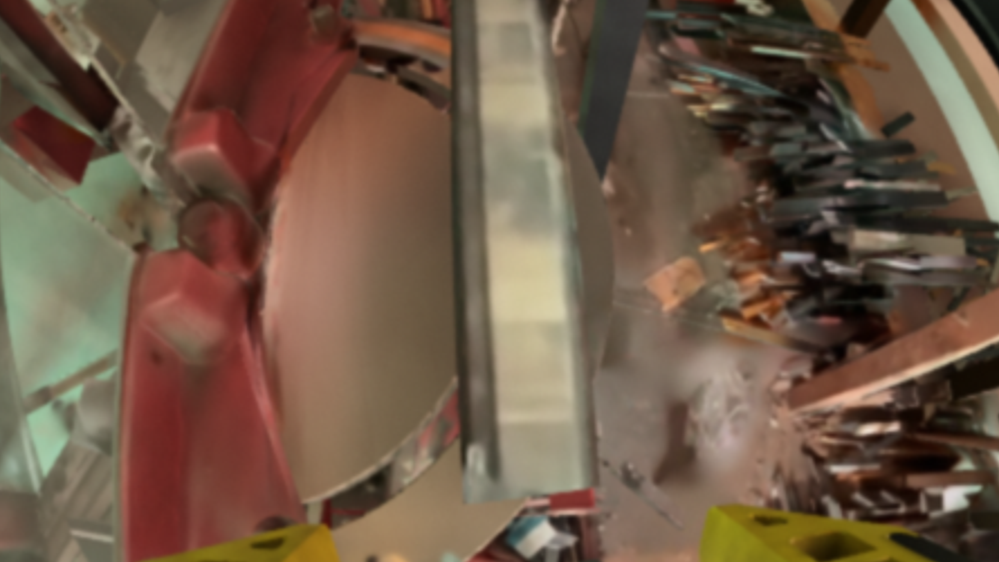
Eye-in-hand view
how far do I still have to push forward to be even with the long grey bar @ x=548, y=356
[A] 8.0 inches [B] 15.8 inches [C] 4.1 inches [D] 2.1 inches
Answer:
D
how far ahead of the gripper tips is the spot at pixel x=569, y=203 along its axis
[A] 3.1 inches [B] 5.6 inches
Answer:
A
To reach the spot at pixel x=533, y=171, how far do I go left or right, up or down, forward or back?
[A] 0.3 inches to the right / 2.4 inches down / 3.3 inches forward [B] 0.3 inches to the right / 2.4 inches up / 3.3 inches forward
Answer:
B
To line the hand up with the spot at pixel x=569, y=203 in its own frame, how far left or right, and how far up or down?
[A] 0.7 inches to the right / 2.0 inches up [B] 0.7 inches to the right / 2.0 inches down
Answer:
A
